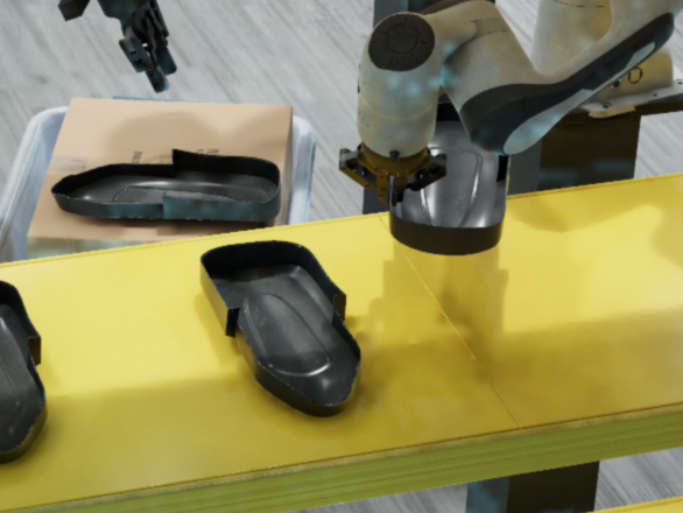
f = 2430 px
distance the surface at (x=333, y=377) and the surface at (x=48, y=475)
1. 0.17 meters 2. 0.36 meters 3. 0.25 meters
2.
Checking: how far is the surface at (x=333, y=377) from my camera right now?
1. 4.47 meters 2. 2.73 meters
2.
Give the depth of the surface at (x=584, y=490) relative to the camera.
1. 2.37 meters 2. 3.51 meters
2.
